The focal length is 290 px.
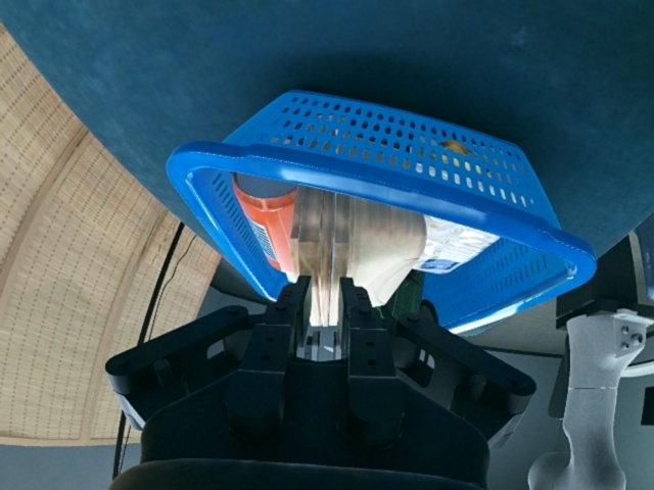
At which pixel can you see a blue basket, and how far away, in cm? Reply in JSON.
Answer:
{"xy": [379, 124], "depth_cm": 17.4}

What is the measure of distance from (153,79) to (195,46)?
0.234 ft

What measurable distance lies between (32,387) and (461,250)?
4.180 feet

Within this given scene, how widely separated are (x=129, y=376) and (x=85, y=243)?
1.097 meters

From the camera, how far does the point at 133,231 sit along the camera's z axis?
1.018 metres

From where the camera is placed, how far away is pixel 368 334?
0.287 ft

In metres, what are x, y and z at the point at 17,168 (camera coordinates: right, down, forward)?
(-0.892, -0.220, 0.489)

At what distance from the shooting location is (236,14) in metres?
0.148

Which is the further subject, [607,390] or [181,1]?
[607,390]

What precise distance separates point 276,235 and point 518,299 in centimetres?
19.4

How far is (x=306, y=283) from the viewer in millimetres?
142

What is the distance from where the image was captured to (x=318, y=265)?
149mm

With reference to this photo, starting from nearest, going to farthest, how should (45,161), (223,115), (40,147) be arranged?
(223,115) < (40,147) < (45,161)

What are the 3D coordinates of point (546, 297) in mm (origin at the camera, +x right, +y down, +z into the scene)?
(156, 37, 167)

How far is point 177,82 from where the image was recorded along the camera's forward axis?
21.4 cm

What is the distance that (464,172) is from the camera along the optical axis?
152 millimetres

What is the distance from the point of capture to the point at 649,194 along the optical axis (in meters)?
0.151

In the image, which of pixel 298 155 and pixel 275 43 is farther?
pixel 275 43
